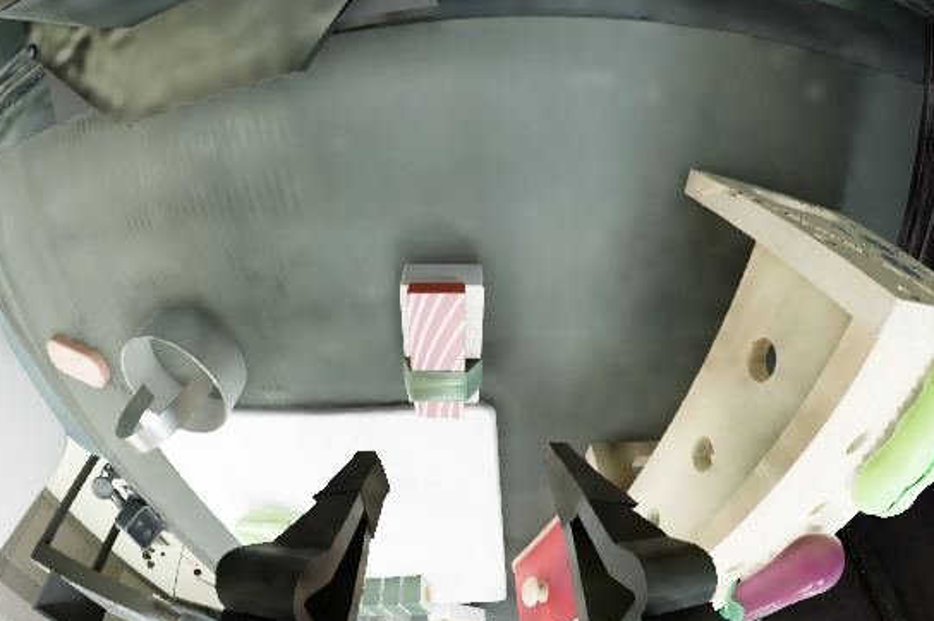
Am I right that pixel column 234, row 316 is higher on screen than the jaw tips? yes
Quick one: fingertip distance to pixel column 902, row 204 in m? 0.340m
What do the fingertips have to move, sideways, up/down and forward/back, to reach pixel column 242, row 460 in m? 0.166m to the left / 0.106m down / 0.100m forward
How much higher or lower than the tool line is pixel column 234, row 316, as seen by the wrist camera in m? 0.021m up
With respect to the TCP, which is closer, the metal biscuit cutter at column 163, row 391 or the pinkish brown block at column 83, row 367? the metal biscuit cutter
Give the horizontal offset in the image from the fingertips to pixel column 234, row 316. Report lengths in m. 0.131m to the left
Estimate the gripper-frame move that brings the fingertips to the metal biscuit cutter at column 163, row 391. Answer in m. 0.202m to the left / 0.035m down / 0.079m forward
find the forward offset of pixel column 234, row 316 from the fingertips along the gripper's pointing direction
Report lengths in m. 0.083m
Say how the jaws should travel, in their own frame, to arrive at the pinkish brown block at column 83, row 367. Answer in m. 0.290m to the left / 0.026m down / 0.081m forward
